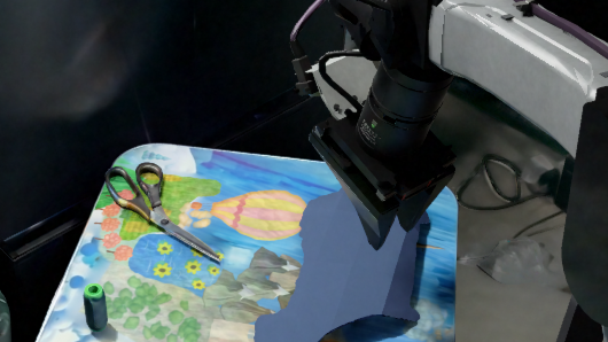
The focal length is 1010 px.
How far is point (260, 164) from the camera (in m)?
1.178
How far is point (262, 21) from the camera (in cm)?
135.0
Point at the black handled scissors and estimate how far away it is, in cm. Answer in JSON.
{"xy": [161, 216], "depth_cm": 110.3}
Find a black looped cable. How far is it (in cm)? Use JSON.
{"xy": [492, 156], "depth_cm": 203.6}
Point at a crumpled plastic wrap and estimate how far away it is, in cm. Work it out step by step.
Pixel: (500, 264)
Opposite edges: (496, 244), (533, 281)
Span in the image = √((533 − 496)² + (281 − 244)²) = 52 px
Actual span ≈ 9.4 cm
Depth = focal length × actual span ÷ span in the image = 1010 × 9.4 ÷ 52 = 182.6 cm
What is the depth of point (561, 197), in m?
1.901
